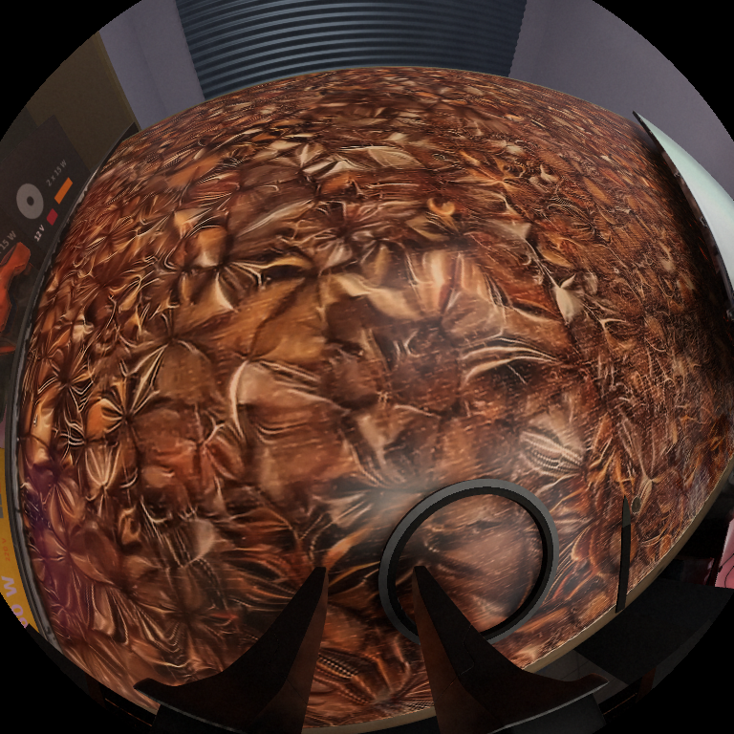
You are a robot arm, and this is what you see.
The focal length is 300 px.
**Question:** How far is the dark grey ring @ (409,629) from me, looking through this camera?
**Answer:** 0.096 m

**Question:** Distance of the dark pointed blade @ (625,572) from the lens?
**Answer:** 0.097 m

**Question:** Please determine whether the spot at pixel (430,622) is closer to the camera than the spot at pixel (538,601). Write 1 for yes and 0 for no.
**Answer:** 1

